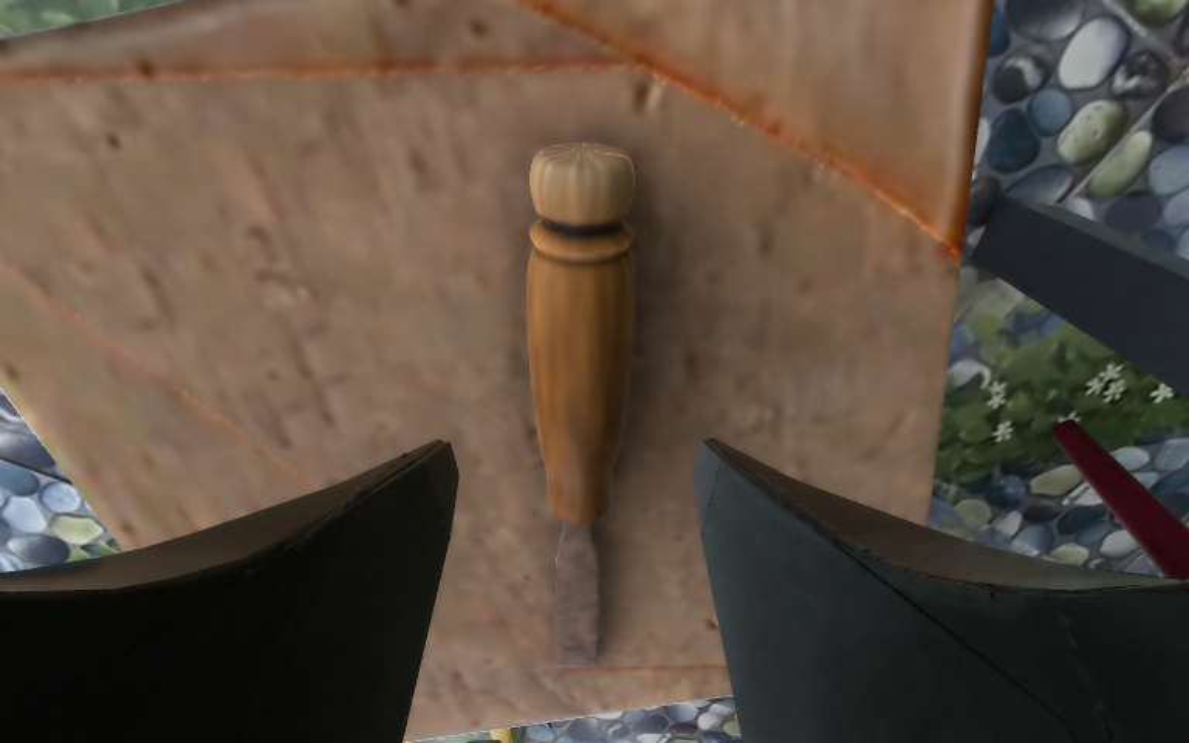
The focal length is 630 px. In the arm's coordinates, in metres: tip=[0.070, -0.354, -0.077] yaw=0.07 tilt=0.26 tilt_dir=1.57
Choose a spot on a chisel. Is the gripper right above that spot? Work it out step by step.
Chisel: at (595, 240)
Going straight down, the gripper lands at: (573, 409)
Gap right in the image ≈ 0.003 m
Gap up in the image ≈ 0.034 m
Image right, in the arm's axes = (cos(yaw), sin(yaw)) = (cos(0.07), sin(0.07)) = (0.998, 0.070)
Image up, in the arm's axes = (-sin(yaw), cos(yaw)) = (-0.070, 0.998)
Move = gap right · image right + gap up · image up = 0.003 · (0.998, 0.070) + 0.034 · (-0.070, 0.998) = (0.001, 0.034) m
Target = tip + move = (0.070, -0.354) + (0.001, 0.034) = (0.071, -0.320) m
Length of the move = √(0.001² + 0.034²) = 0.034 m
Lined up (within 0.02 m)? 0.034 ≥ 0.02, so no
